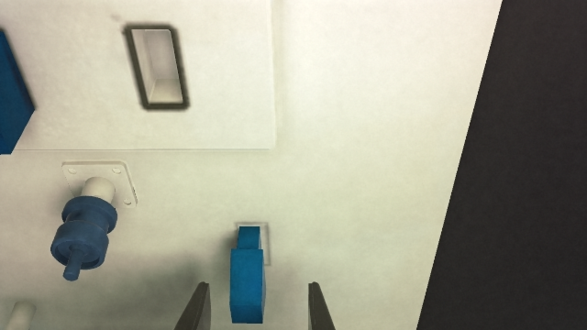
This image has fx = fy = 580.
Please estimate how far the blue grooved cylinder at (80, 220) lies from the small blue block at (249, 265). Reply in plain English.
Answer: Around 0.048 m.
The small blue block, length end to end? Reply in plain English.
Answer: 0.029 m end to end.
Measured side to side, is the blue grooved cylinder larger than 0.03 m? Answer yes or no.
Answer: no
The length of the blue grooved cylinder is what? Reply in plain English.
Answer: Approximately 0.023 m.
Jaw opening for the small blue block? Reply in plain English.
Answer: My estimate is 0.010 m.
